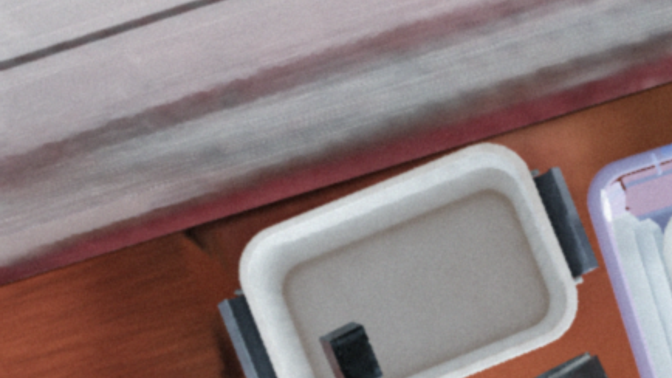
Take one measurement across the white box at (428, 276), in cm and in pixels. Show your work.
Real size ≈ 28.4 cm
Endpoints: (237, 354), (578, 216)
Size in pixels = √((578 − 237)² + (354 − 216)²) = 368 px
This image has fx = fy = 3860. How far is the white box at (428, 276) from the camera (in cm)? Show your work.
Depth = focal length × real size / size in pixels = 3860 × 28.4 / 368 = 297.9 cm
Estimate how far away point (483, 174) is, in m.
3.054
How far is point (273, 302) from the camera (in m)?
3.050
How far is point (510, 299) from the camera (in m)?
3.104
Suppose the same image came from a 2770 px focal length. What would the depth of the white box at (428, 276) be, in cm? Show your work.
Depth = focal length × real size / size in pixels = 2770 × 28.4 / 368 = 213.8 cm
